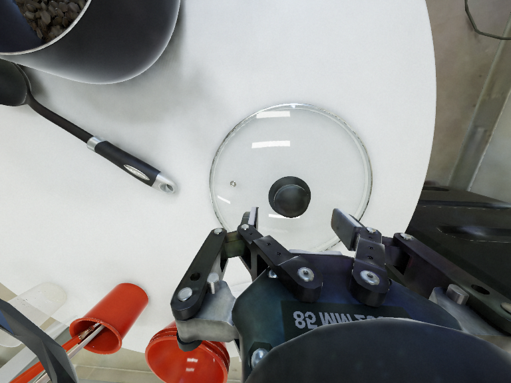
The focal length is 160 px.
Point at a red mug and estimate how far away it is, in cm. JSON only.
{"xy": [120, 319], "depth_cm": 28.8}
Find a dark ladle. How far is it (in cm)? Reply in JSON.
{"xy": [18, 89], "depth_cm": 23.6}
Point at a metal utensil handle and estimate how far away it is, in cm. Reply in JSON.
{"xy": [78, 348], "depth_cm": 28.3}
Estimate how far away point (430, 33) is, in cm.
19.1
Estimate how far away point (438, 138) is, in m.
0.873
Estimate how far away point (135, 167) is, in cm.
23.8
